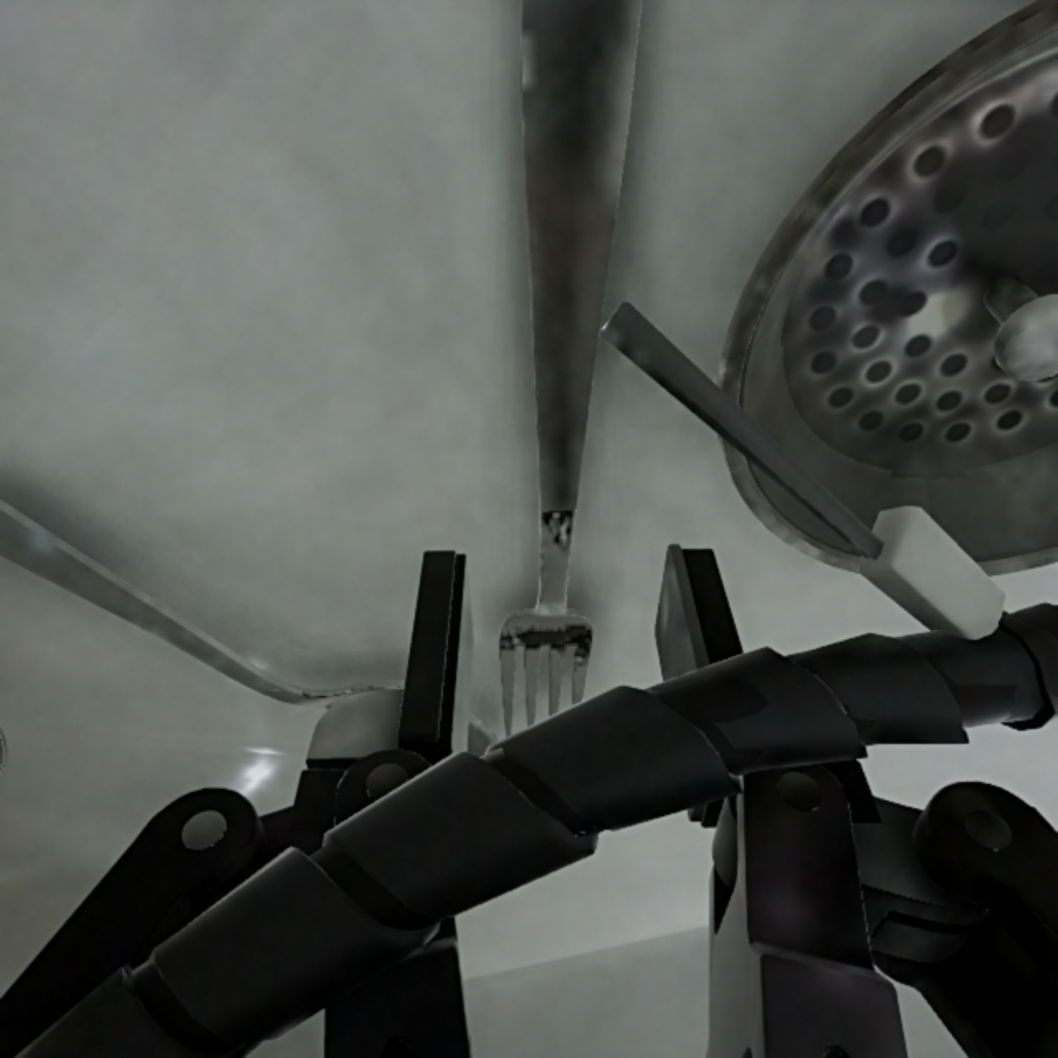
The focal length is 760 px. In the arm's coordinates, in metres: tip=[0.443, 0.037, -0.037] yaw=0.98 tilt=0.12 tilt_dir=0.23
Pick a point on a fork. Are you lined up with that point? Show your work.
Fork: at (566, 136)
Where the gripper would land: (560, 523)
Error right in the image ≈ 0.000 m
Error up in the image ≈ 0.065 m
Image right, in the arm's axes = (cos(yaw), sin(yaw)) = (cos(0.98), sin(0.98)) = (0.557, 0.830)
Image up, in the arm's axes = (-sin(yaw), cos(yaw)) = (-0.830, 0.557)
Move = error right · image right + error up · image up = 0.000 · (0.557, 0.830) + 0.065 · (-0.830, 0.557) = (-0.054, 0.036) m
New position = tip + move = (0.443, 0.037) + (-0.054, 0.036) = (0.389, 0.073) m
Length of the move = √((-0.054)² + 0.036²) = 0.065 m
Lined up (within 0.02 m)? 0.065 ≥ 0.02, so no
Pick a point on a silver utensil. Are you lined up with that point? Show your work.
Silver utensil: at (80, 569)
Where the gripper would land: (560, 523)
Error right in the image ≈ -0.094 m
Error up in the image ≈ -0.012 m
Image right, in the arm's axes = (cos(yaw), sin(yaw)) = (cos(0.98), sin(0.98)) = (0.557, 0.830)
Image up, in the arm's axes = (-sin(yaw), cos(yaw)) = (-0.830, 0.557)
Move = error right · image right + error up · image up = -0.094 · (0.557, 0.830) + (-0.012) · (-0.830, 0.557) = (-0.042, -0.085) m
New position = tip + move = (0.443, 0.037) + (-0.042, -0.085) = (0.401, -0.048) m
Length of the move = √((-0.042)² + (-0.085)²) = 0.095 m
Lined up (within 0.02 m)? 0.095 ≥ 0.02, so no
